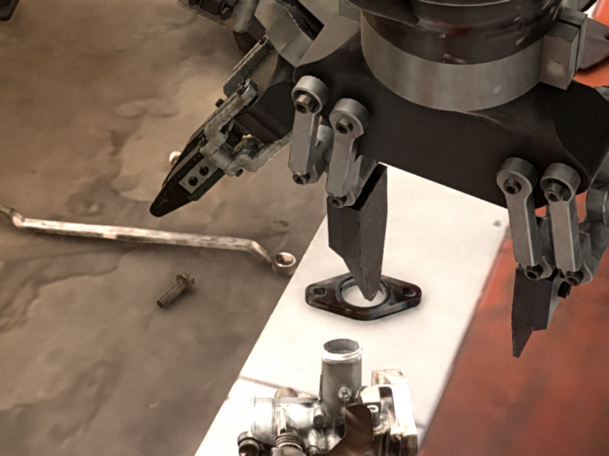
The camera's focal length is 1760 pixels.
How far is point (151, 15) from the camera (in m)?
1.246
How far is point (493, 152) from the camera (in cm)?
49.6
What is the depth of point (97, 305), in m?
1.008
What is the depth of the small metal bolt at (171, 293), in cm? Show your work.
Physical span ~ 2.7 cm
Opposite edges: (159, 306), (191, 274)
Span in the image = sqrt((191 - 159)**2 + (306 - 274)**2) = 45 px
Depth = focal length * physical span / span in the image = 1760 * 2.7 / 45 = 105.6 cm
